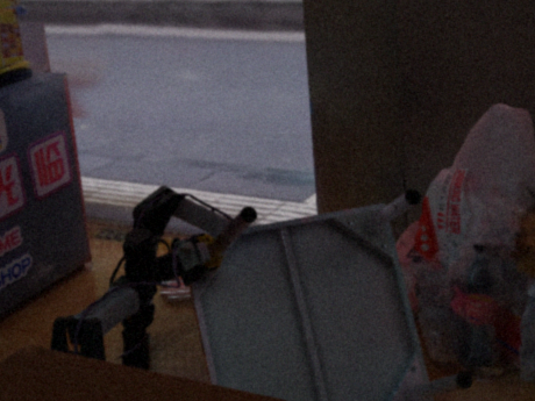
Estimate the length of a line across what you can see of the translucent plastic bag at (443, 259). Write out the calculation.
Actual size ≈ 48.8 cm
Edges: (437, 360), (450, 168)
Size in pixels = √((450 − 437)² + (360 − 168)²) = 192 px
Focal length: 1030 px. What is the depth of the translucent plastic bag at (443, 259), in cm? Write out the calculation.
Distance from the camera = focal length × actual size ÷ size in pixels = 1030 × 48.8 ÷ 192 = 261.8 cm
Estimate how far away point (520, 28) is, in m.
2.766
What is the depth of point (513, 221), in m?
2.527
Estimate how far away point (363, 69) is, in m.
3.054
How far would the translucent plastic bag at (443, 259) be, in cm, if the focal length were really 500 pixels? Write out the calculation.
Distance from the camera = focal length × actual size ÷ size in pixels = 500 × 48.8 ÷ 192 = 127.1 cm
